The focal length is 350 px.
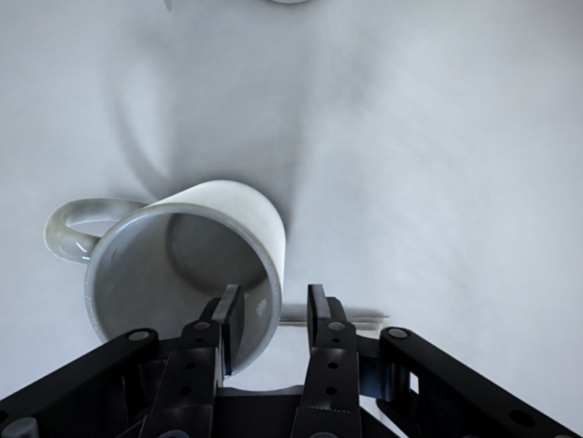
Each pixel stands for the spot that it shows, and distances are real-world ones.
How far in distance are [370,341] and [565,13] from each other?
0.776 ft

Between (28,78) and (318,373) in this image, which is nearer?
(318,373)

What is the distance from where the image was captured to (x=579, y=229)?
23.9cm

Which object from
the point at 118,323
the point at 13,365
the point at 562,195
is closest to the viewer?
the point at 118,323

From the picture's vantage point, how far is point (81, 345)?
0.256 metres

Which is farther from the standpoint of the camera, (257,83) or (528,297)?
(528,297)

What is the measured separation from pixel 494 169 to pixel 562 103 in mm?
56

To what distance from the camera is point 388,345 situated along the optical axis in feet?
0.340

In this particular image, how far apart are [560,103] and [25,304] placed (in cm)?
38.6

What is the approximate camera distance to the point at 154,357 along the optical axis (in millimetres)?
105

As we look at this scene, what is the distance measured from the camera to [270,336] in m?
0.148

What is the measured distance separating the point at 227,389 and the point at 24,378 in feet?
0.875

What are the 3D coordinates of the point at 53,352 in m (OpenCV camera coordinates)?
(-0.176, 0.098, 0.257)

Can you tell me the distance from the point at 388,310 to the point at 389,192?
0.085 metres

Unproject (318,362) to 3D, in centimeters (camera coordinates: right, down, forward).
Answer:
(0.7, 3.6, 8.7)

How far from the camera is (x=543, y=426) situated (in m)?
0.071

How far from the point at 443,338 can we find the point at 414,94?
6.78 inches

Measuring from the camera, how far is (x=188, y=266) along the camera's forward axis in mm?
237

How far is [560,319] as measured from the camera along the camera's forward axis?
25.3cm

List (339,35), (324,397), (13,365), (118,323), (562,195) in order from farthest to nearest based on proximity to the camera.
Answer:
(13,365) > (562,195) > (339,35) > (118,323) > (324,397)

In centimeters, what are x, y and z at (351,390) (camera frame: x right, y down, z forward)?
(1.3, 3.7, 7.6)

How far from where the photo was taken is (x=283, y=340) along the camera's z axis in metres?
0.242

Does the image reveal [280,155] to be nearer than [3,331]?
Yes
